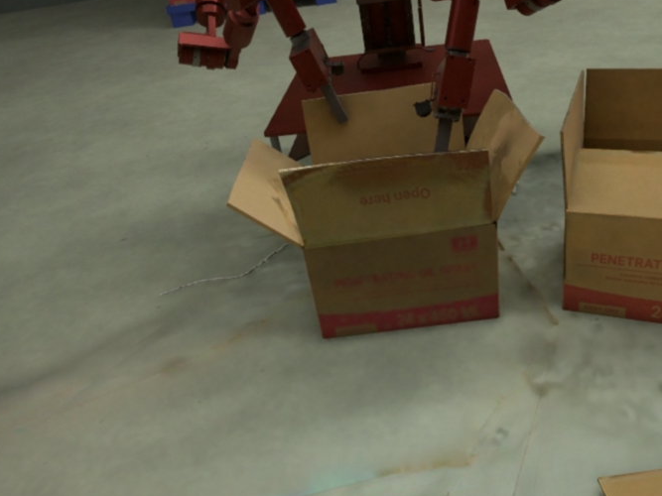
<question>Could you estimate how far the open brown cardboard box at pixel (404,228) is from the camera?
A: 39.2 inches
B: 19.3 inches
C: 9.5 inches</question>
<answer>A</answer>
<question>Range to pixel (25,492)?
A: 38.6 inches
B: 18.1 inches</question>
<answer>A</answer>
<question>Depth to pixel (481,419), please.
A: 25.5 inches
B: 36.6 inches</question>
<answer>B</answer>
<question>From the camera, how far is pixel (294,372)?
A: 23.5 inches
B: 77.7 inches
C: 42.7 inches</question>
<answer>C</answer>
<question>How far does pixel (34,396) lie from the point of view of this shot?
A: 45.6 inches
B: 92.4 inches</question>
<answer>A</answer>
